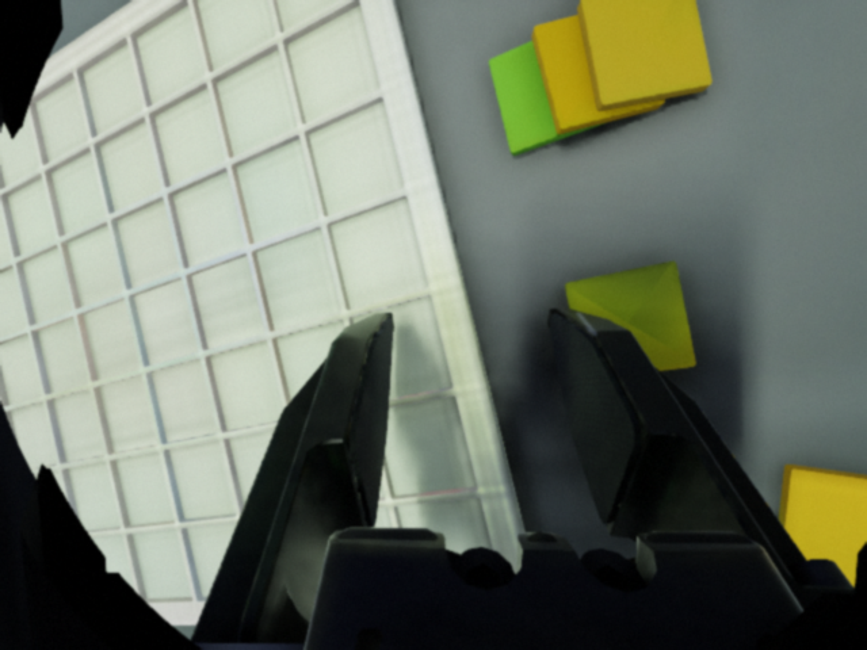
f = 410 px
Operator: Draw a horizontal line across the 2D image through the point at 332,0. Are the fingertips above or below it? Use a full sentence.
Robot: The fingertips appear below the point at 332,0 in the 2D image.
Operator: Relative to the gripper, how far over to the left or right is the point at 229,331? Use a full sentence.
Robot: The lateral offset of the point at 229,331 from the gripper fingertips is 0.084m to the left.
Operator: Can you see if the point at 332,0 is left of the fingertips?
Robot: Yes.
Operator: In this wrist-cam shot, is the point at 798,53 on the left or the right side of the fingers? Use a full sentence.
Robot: Aligning the TCP with the point at 798,53 requires a shift to the right.
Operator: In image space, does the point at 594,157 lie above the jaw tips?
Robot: Yes.
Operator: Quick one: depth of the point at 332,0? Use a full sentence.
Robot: The image puts the point at 332,0 at a depth of 0.125m.
